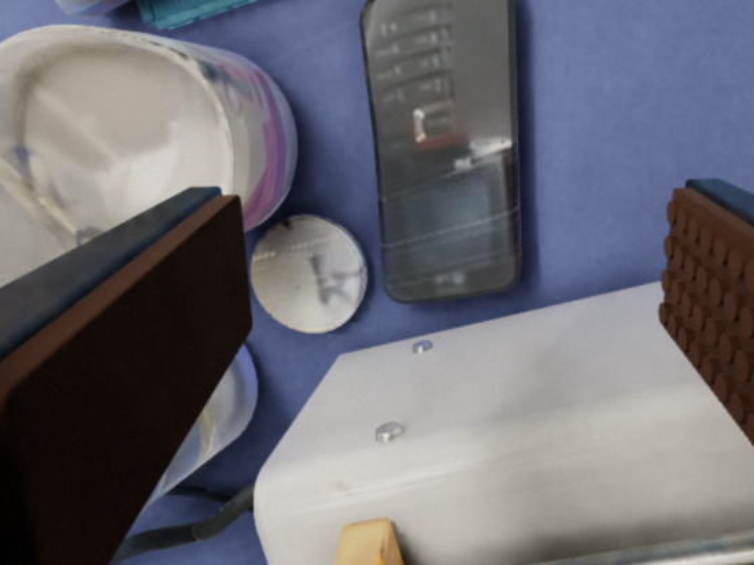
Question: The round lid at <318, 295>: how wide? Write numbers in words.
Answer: Forty-three millimetres

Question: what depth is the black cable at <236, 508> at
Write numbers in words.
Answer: Two hundred twenty millimetres

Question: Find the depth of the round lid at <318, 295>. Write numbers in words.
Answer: Two hundred forty-four millimetres

